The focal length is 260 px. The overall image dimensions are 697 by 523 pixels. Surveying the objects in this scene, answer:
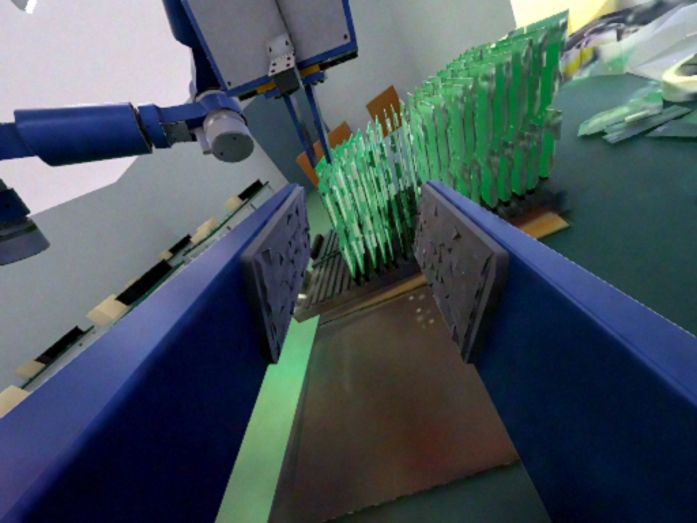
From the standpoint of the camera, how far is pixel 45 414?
18 mm

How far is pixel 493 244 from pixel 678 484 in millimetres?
30

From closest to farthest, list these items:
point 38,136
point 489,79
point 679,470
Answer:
point 679,470 < point 489,79 < point 38,136

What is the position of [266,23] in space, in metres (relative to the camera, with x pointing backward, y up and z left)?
(-0.252, 0.234, 0.081)

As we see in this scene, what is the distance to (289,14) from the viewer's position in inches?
9.77

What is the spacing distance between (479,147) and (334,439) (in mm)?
370

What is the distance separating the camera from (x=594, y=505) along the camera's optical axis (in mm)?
26

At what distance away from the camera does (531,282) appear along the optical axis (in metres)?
0.035

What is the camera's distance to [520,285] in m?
0.037

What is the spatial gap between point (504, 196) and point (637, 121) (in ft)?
0.670

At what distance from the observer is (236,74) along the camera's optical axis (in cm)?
27.6

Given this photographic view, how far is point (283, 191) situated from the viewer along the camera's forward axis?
2.96 inches

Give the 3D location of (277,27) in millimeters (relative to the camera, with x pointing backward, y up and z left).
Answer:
(-254, 231, 71)

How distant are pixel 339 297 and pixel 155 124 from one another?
13.96 inches

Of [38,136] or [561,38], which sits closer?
[561,38]

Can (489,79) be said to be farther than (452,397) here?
Yes

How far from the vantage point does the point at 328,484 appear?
0.752ft
